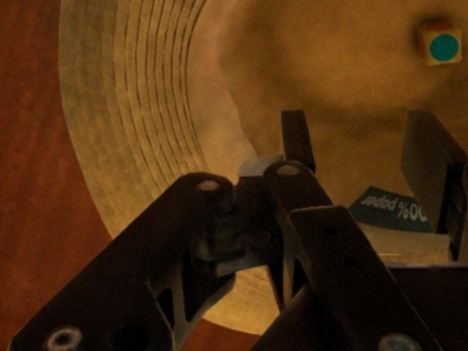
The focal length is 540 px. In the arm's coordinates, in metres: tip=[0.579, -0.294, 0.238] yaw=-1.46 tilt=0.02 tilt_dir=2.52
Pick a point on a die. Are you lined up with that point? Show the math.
Die: pixel (447, 47)
Spot straight below the gripper: (304, 14)
Offset right in the picture ≈ 0.079 m
Offset up in the picture ≈ -0.014 m
Picture right, in the arm's axes = (cos(yaw), sin(yaw)) = (cos(-1.46), sin(-1.46)) = (0.111, -0.994)
Picture up, in the arm's axes = (-sin(yaw), cos(yaw)) = (0.994, 0.111)
Move = offset right · picture right + offset up · picture up = 0.079 · (0.111, -0.994) + (-0.014) · (0.994, 0.111) = (-0.005, -0.080) m
New position = tip + move = (0.579, -0.294) + (-0.005, -0.080) = (0.574, -0.374) m
Length of the move = √((-0.005)² + (-0.080)²) = 0.080 m
Lined up (within 0.02 m)? 0.080 ≥ 0.02, so no
